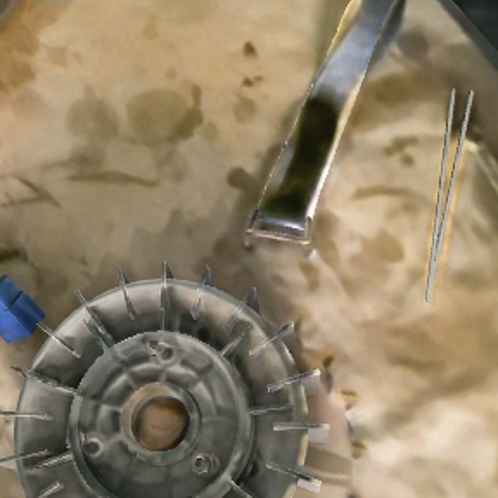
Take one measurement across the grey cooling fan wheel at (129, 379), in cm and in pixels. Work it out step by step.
Actual size ≈ 13.2 cm
Edge pixels: (24, 379), (319, 379)
Size in pixels = 319 - 24 = 295 px
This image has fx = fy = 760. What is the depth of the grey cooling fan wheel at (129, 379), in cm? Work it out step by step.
Distance from the camera = focal length · actual size / size in pixels = 760 · 13.2 / 295 = 34.0 cm
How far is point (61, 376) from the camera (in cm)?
35.2
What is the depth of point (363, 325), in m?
0.38
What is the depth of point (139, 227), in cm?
41.2
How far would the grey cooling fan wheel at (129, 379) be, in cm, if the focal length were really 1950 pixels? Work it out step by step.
Distance from the camera = focal length · actual size / size in pixels = 1950 · 13.2 / 295 = 87.3 cm
